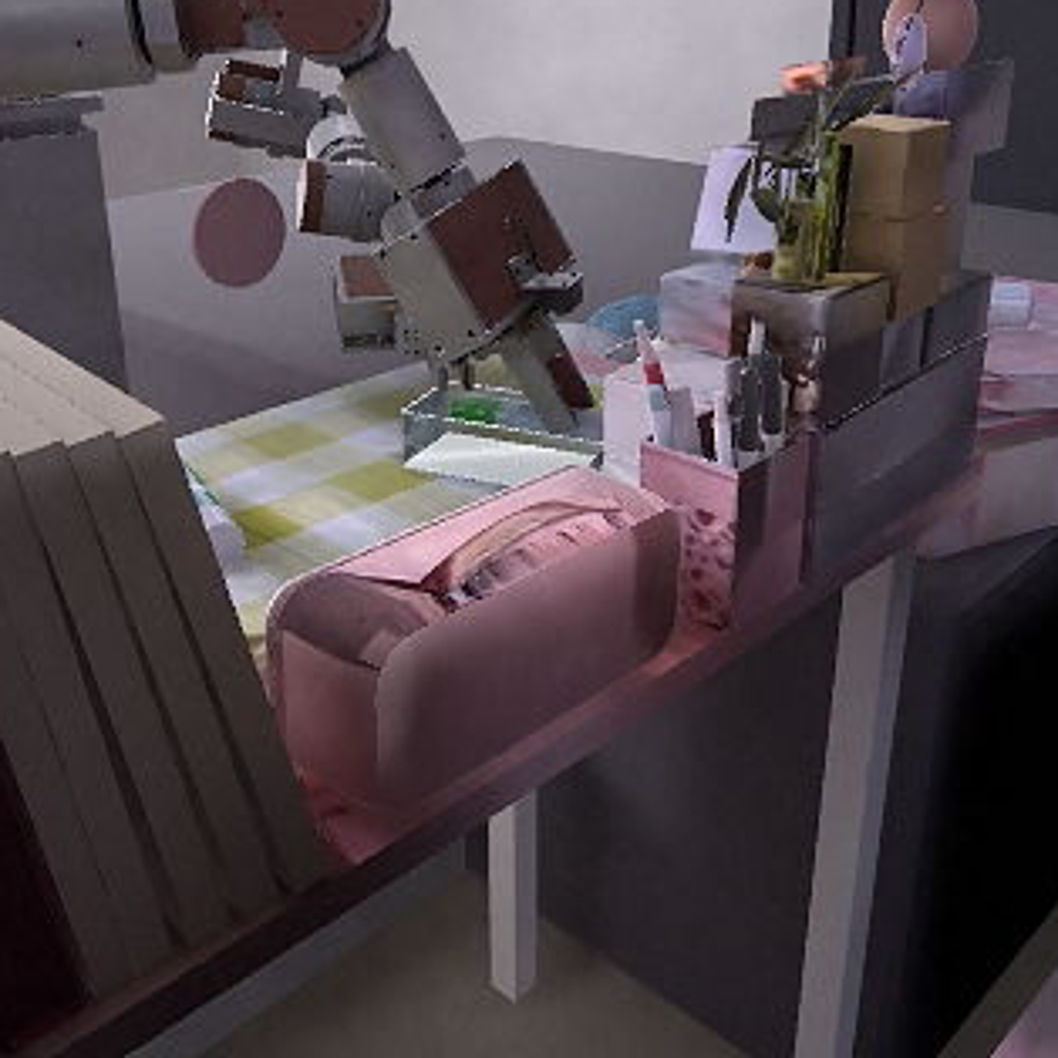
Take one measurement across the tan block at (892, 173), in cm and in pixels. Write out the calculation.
Physical span ~ 6.0 cm
Endpoints: (892, 114), (892, 219)
Span in pixels = 219 - 114 = 105 px
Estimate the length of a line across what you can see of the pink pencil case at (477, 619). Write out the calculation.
Physical span ~ 10.9 cm
Endpoints: (436, 519), (527, 737)
Span in pixels = sqrt((527 - 436)**2 + (737 - 519)**2) = 236 px
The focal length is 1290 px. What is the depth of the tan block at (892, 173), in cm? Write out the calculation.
Depth = focal length * physical span / span in pixels = 1290 * 6.0 / 105 = 73.7 cm
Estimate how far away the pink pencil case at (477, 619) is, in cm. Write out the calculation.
Depth = focal length * physical span / span in pixels = 1290 * 10.9 / 236 = 59.6 cm
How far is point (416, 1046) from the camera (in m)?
1.309
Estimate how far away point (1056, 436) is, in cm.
106.8
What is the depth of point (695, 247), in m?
0.867
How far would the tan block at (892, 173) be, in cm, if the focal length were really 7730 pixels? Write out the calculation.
Depth = focal length * physical span / span in pixels = 7730 * 6.0 / 105 = 441.7 cm
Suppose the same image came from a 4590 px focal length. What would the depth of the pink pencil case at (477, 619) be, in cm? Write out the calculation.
Depth = focal length * physical span / span in pixels = 4590 * 10.9 / 236 = 212.0 cm
